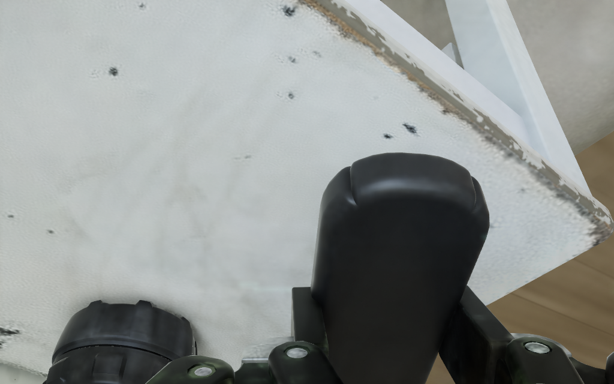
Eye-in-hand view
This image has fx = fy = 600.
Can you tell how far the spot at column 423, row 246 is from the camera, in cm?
Approximately 13.7 centimeters

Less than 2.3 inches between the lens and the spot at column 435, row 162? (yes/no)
No

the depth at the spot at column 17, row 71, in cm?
Approximately 18.8 centimeters

